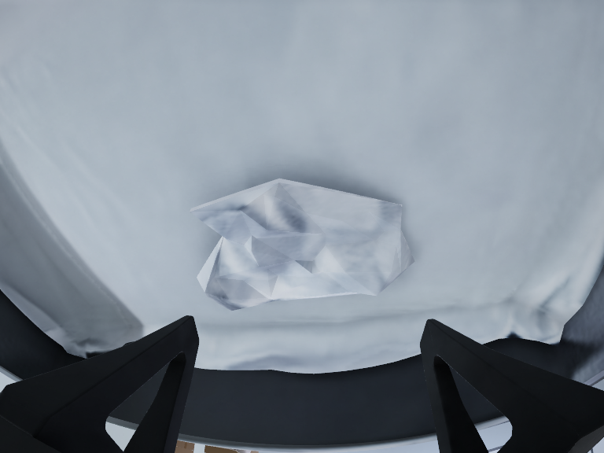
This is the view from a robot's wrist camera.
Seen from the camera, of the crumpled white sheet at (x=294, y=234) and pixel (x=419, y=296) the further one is pixel (x=419, y=296).
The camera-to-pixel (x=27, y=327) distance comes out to 0.169 m.
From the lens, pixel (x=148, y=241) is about 0.145 m away.
